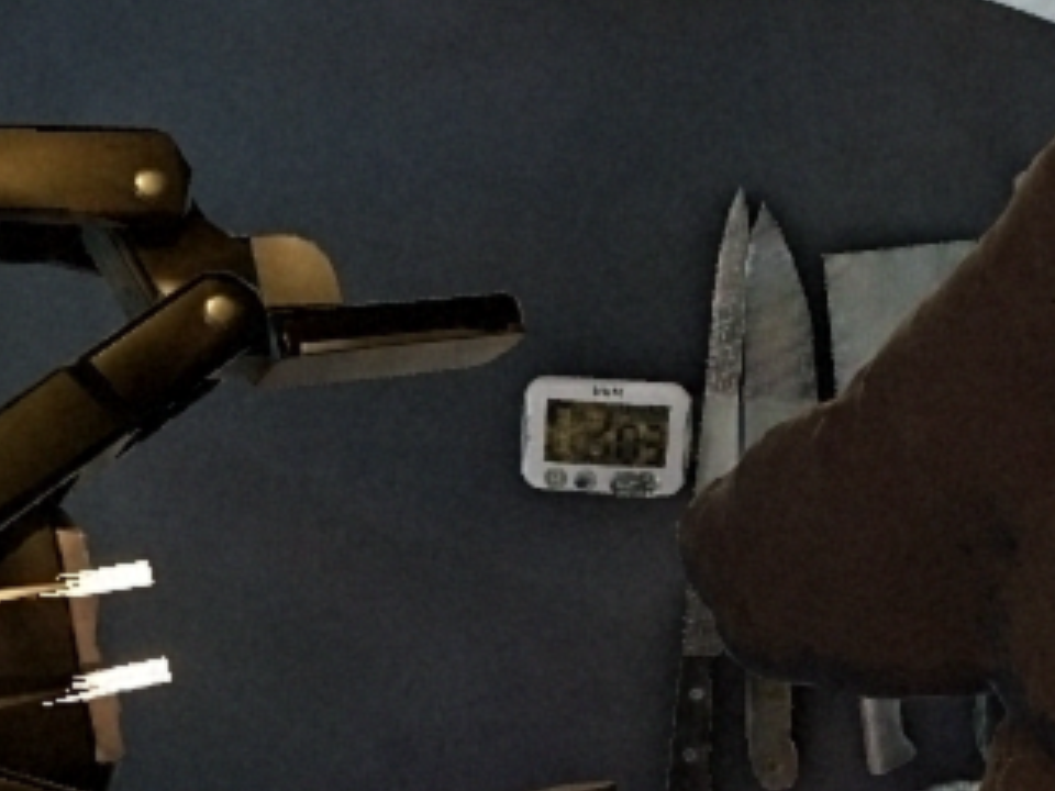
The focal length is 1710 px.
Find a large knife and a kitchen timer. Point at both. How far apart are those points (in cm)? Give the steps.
Large knife: at (796, 390), depth ≈ 88.5 cm
Kitchen timer: at (595, 436), depth ≈ 87.0 cm
Gap in the image plane ≈ 10.5 cm
Depth gap = 88.5 - 87.0 = 1.5 cm
Total distance = √(gap in the image plane² + depth gap²) = √(10.5² + 1.5²) = 10.6 cm
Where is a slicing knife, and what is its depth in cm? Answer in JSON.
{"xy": [693, 779], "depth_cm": 95.3}
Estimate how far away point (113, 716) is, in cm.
22.0
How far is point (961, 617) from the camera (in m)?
0.254
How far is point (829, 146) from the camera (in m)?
0.863
